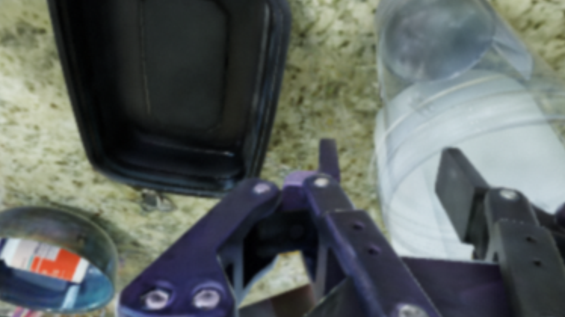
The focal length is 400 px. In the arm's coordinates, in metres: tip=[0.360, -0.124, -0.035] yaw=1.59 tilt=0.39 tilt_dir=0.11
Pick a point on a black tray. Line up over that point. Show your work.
Black tray: pixel (209, 44)
Going straight down, the gripper lands at: (381, 146)
Gap right in the picture ≈ -0.108 m
Gap up in the picture ≈ -0.034 m, ignoring height (the point only appears above the landing spot because of the viewpoint)
Picture right, in the arm's axes = (cos(yaw), sin(yaw)) = (cos(1.59), sin(1.59)) = (-0.019, 1.000)
Picture up, in the arm's axes = (-sin(yaw), cos(yaw)) = (-1.000, -0.019)
Move = gap right × picture right + gap up × picture up = -0.108 × (-0.019, 1.000) + (-0.034) × (-1.000, -0.019) = (0.036, -0.107) m
Goal = tip + move = (0.360, -0.124) + (0.036, -0.107) = (0.396, -0.231) m
Distance to move = √(0.036² + (-0.107)²) = 0.113 m
Already lined up (within 0.02 m)? 0.113 ≥ 0.02, so no
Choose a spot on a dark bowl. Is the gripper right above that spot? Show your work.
Dark bowl: pixel (56, 230)
Going straight down, the gripper lands at: (381, 146)
Gap right in the picture ≈ -0.294 m
Gap up in the picture ≈ -0.244 m
Picture right, in the arm's axes = (cos(yaw), sin(yaw)) = (cos(1.59), sin(1.59)) = (-0.019, 1.000)
Picture up, in the arm's axes = (-sin(yaw), cos(yaw)) = (-1.000, -0.019)
Move = gap right × picture right + gap up × picture up = -0.294 × (-0.019, 1.000) + (-0.244) × (-1.000, -0.019) = (0.250, -0.289) m
Goal = tip + move = (0.360, -0.124) + (0.250, -0.289) = (0.610, -0.413) m
Distance to move = √(0.250² + (-0.289)²) = 0.382 m
Lined up (within 0.02 m)? 0.382 ≥ 0.02, so no
